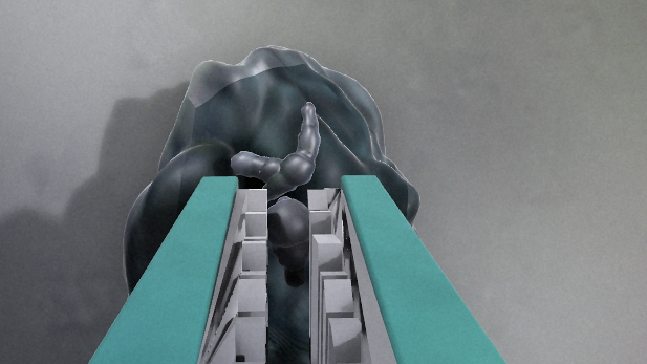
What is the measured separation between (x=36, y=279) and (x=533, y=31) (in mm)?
125

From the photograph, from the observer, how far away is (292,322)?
0.354 ft

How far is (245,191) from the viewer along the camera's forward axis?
0.076 meters

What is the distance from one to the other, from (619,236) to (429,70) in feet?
0.184

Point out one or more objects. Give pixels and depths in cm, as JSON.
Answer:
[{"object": "dark grey branched fragment", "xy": [303, 169], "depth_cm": 10.2}]

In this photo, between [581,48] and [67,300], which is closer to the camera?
[67,300]

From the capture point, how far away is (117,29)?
6.12 inches

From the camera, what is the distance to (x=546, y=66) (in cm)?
16.4

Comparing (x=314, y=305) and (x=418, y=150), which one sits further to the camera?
(x=418, y=150)

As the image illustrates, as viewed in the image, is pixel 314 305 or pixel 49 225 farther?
pixel 49 225

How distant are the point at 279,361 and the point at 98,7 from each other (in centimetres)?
9.3

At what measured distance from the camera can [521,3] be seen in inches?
6.57

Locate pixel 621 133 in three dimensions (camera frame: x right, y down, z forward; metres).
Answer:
(0.069, -0.011, 0.162)

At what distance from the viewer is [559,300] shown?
15.1 cm

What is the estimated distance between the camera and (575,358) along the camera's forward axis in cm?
14.9

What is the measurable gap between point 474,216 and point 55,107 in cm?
9.6

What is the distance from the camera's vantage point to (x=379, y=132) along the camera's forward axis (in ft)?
0.429

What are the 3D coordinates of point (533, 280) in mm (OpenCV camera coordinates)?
(46, 21, 152)
